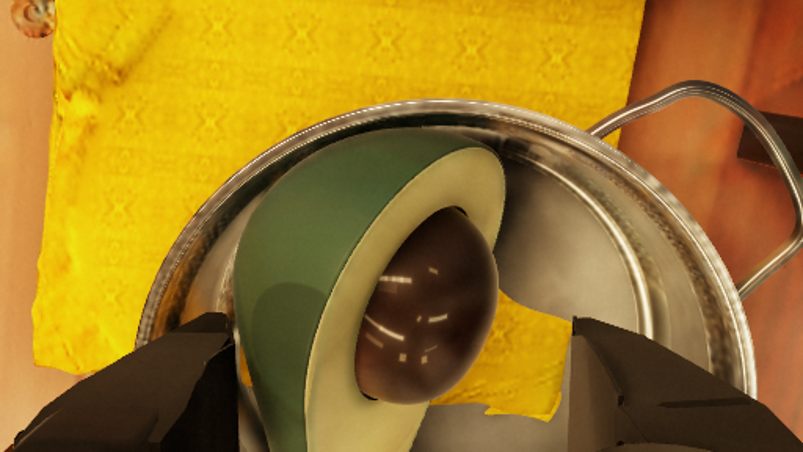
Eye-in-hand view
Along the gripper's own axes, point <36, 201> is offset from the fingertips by 3 inches to the left, 1 inch up and 1 inch forward.
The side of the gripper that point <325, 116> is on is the left.
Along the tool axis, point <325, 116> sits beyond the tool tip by 1 inch.
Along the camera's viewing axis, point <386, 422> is 6 inches out.
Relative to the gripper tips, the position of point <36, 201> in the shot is higher.
